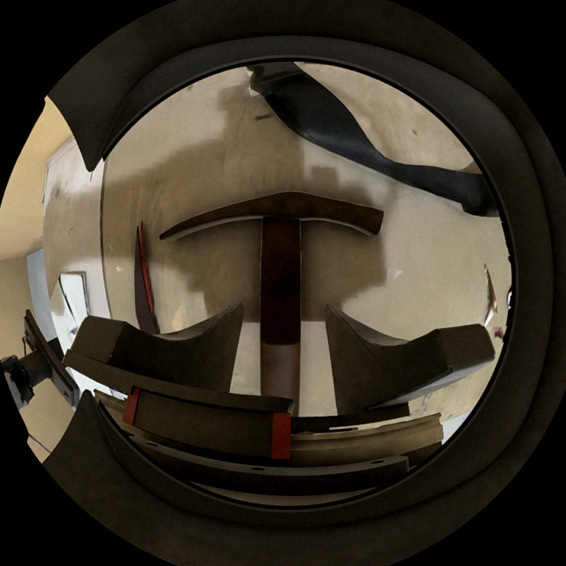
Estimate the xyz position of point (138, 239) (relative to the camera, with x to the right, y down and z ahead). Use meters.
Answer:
(-0.129, -0.039, 0.152)

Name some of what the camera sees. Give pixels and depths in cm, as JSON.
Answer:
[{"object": "brown wooden handled hammer", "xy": [283, 219], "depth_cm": 13.6}]

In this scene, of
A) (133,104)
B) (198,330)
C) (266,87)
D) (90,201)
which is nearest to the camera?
(133,104)

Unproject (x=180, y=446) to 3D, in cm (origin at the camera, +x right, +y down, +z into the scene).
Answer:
(-1.9, 3.0, 2.7)

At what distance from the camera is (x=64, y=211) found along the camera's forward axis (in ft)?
0.507

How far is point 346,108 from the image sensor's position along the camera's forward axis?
13.1cm

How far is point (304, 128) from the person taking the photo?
137 mm

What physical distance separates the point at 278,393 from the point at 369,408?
0.364ft

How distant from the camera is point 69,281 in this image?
16.4cm

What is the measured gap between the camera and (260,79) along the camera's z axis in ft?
0.390

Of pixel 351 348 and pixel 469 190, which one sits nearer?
pixel 351 348

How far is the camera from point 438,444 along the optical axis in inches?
0.97

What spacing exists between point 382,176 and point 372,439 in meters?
0.175

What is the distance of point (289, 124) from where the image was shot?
137 mm

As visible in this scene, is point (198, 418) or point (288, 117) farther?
point (288, 117)

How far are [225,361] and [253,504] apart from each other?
0.111m

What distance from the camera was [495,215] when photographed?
11.3 cm

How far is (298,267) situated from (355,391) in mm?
90
